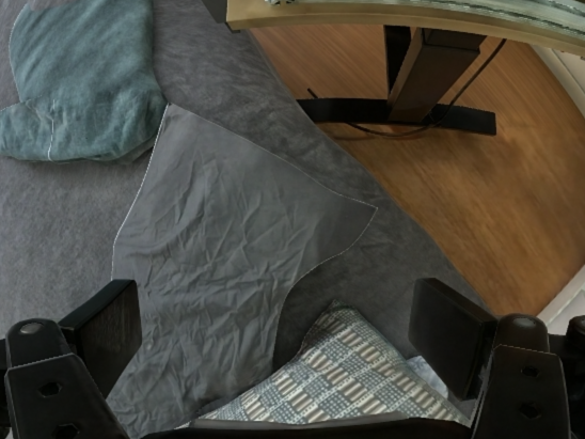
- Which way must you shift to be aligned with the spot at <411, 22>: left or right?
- Right.
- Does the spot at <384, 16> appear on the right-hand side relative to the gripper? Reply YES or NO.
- YES.
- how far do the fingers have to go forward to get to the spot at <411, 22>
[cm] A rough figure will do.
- Around 26 centimeters.
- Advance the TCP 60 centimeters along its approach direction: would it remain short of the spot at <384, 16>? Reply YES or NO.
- NO.
